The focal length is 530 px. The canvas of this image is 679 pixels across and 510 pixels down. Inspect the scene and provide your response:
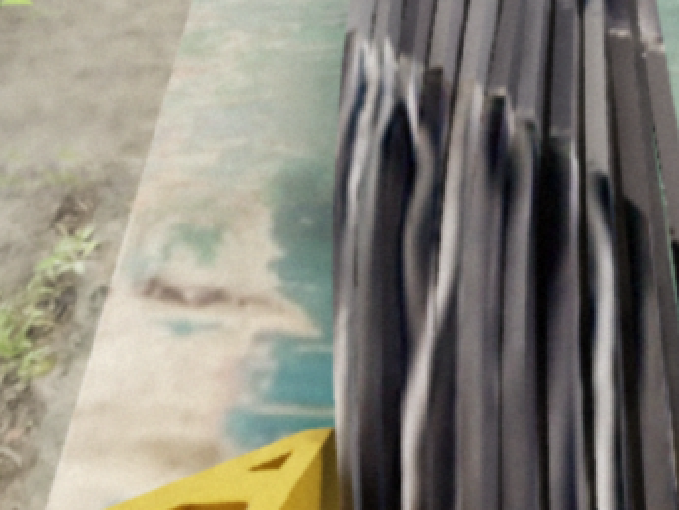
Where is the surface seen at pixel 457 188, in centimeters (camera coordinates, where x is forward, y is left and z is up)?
(8.1, -1.9, 1.1)

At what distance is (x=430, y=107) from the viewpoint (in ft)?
0.288

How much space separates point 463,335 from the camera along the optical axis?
0.077 metres

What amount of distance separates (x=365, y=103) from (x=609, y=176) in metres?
0.045

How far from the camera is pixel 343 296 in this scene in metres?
0.087

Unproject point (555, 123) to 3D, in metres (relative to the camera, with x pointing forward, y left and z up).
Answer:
(0.079, -0.036, 0.022)

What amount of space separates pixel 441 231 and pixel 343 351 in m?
0.023

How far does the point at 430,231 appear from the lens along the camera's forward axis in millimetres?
82

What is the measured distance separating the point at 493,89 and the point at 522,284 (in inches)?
1.32

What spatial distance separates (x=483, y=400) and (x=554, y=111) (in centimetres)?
4.6

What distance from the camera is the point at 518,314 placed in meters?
0.075

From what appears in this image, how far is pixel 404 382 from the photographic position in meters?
0.080

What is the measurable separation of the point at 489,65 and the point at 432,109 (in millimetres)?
14

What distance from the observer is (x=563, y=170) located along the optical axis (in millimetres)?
77

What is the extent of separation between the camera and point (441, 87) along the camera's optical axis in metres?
0.087

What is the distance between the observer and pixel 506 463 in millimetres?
73

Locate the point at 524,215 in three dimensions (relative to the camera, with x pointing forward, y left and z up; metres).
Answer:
(0.077, -0.029, 0.006)
